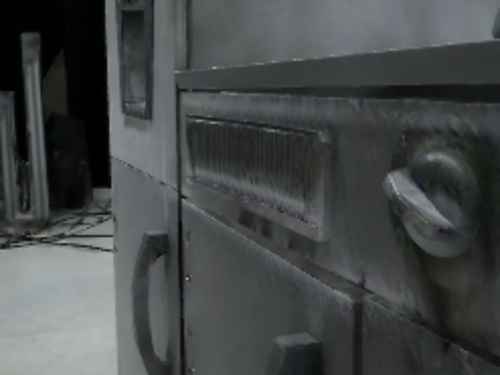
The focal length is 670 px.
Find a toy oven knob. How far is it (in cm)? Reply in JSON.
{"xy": [434, 193], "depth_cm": 20.7}
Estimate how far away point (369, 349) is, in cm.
26.1
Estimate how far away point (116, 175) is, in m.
0.704
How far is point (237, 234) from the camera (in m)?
0.383
